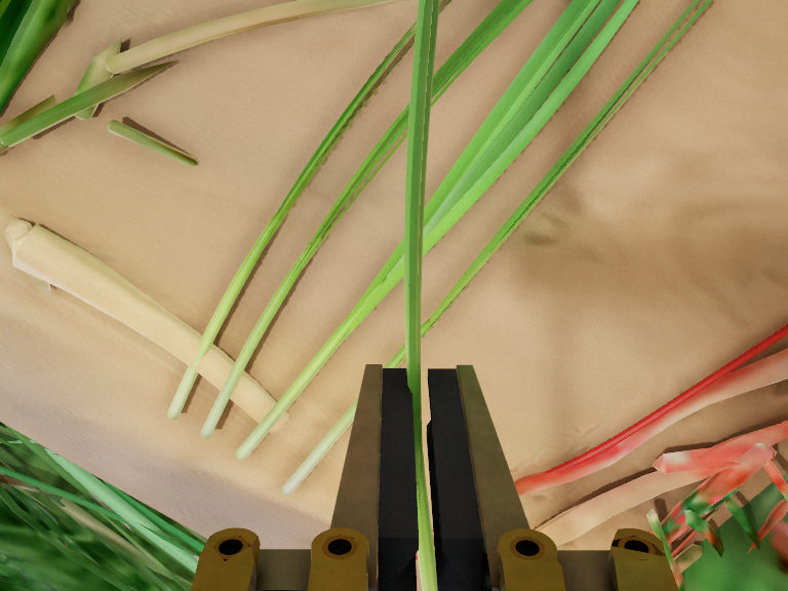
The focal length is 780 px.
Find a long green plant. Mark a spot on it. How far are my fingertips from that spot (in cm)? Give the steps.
Where the fingertips would meet: pixel (419, 405), depth ≈ 20.6 cm
Long green plant: pixel (503, 147), depth ≈ 28.8 cm
Forward = object depth - fingertip depth = 28.8 - 20.6 = 8.2 cm
Right of the fingertips ≈ 3.4 cm
Down from the fingertips ≈ -8.4 cm
Distance = sqrt(forward^2 + right^2 + down^2) = sqrt(8.2^2 + 3.4^2 + (-8.4)^2) = 12.2 cm
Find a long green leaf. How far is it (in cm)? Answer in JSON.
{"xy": [411, 202], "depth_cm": 17.2}
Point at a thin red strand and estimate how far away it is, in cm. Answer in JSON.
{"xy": [591, 454], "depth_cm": 33.7}
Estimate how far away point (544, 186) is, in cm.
28.8
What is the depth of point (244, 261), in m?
0.308
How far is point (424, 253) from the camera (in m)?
0.304
